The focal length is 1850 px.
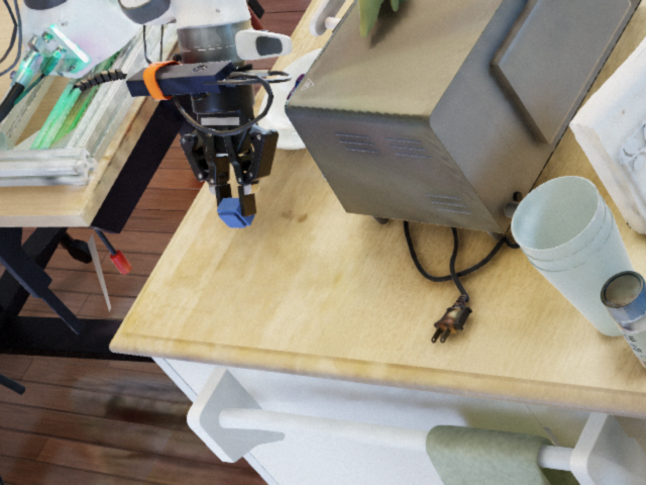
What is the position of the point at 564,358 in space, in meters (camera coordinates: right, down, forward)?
(0.239, 0.114, 1.841)

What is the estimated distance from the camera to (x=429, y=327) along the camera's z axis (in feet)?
6.447

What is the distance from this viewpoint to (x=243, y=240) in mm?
2221

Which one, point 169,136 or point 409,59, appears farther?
point 169,136

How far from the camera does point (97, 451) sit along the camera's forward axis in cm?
356.4

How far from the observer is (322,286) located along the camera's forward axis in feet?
6.873

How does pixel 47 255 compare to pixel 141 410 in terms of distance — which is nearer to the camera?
pixel 141 410

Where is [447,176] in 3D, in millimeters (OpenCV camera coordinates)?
(129, -68, 1922)

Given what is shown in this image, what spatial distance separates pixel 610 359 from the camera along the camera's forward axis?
1.811m

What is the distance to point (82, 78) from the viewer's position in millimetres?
2664

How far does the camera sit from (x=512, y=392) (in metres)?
1.854

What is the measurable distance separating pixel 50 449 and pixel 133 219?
58.9cm

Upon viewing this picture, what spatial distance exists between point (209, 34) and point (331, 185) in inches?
9.06

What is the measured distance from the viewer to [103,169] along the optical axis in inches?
100.90

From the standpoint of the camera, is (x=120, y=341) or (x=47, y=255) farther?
(x=47, y=255)

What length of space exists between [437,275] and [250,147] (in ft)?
1.028

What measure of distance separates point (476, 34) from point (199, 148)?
461 millimetres
